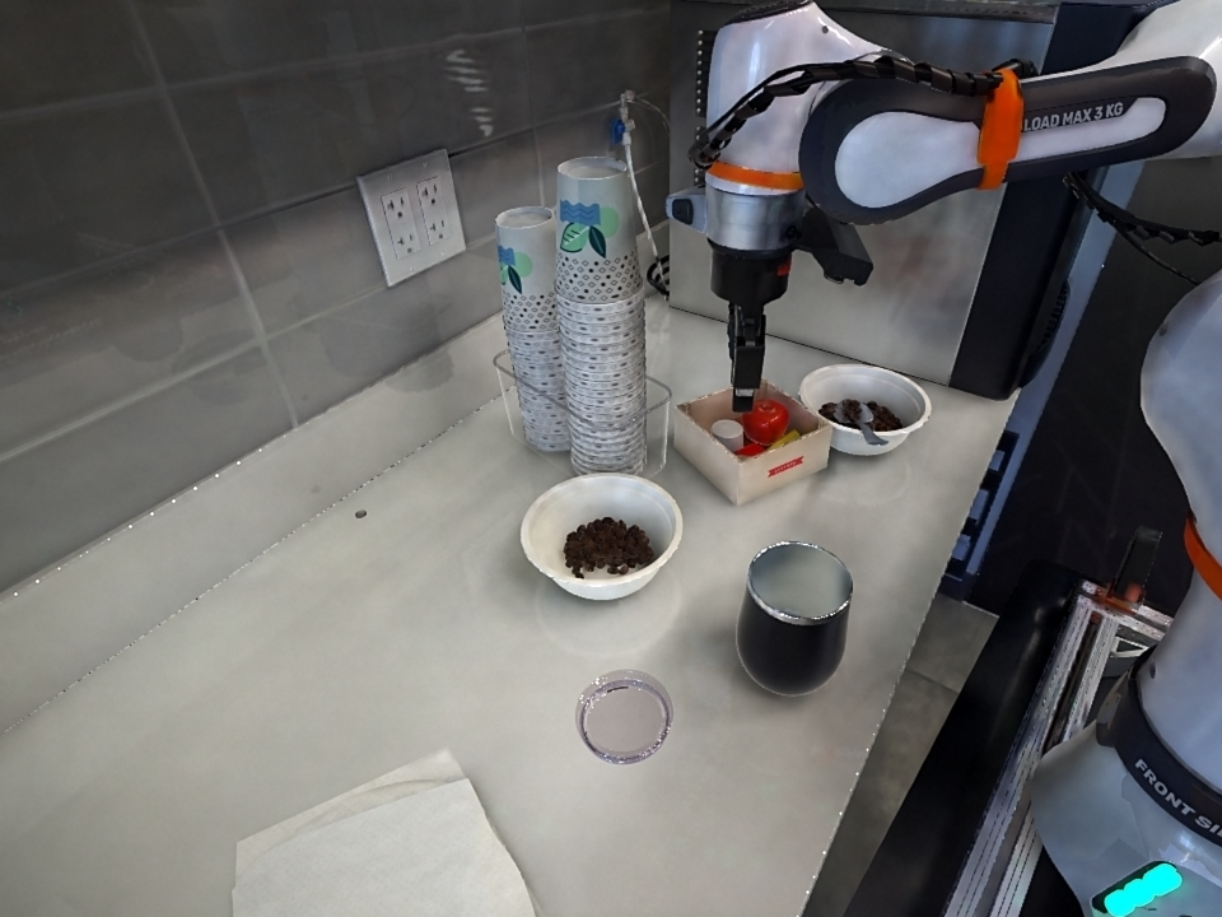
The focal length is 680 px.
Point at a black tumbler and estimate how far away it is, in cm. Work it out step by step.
Position in the image: (796, 651)
Opposite edges: (779, 693), (809, 543)
Span in the image = sqrt((809 - 779)**2 + (693 - 543)**2) = 153 px
True span ~ 12.1 cm
Depth = focal length * true span / span in the image = 680 * 12.1 / 153 = 53.8 cm
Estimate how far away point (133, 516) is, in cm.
58.8
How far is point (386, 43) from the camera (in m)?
0.64
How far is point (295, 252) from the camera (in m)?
0.63
